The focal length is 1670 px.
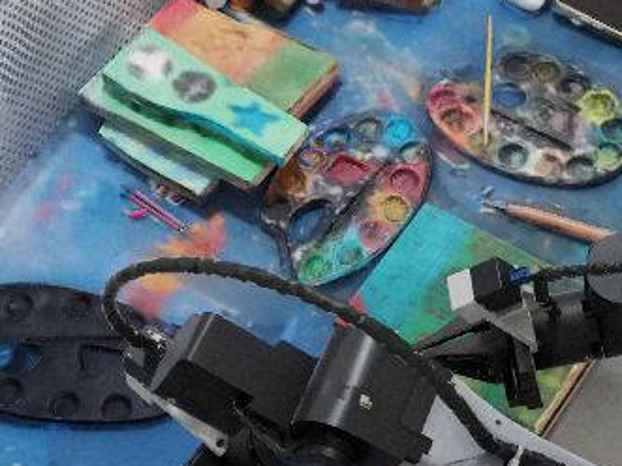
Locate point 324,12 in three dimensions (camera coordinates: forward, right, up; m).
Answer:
(1.818, 0.014, 0.241)

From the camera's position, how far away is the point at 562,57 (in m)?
1.767

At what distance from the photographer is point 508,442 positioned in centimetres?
96.4

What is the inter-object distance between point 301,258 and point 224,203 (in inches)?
4.28

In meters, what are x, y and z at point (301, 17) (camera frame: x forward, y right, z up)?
(1.816, -0.010, 0.235)

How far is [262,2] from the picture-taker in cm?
183.1

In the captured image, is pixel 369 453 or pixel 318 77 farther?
pixel 318 77

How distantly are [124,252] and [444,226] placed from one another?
0.318m

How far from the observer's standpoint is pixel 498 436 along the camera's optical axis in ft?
3.194

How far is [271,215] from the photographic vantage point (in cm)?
167.4

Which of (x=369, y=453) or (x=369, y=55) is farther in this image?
(x=369, y=55)

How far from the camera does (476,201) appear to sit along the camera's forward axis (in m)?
1.674

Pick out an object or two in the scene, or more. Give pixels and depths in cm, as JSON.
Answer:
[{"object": "colourful paint palette", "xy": [384, 186], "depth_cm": 167.7}, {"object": "dirty paint palette", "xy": [547, 126], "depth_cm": 170.7}]

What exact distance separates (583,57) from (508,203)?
0.665 ft

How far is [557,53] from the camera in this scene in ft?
5.807

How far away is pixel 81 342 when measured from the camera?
160.3 cm

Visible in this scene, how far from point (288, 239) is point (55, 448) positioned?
30.7cm

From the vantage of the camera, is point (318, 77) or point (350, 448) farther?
point (318, 77)
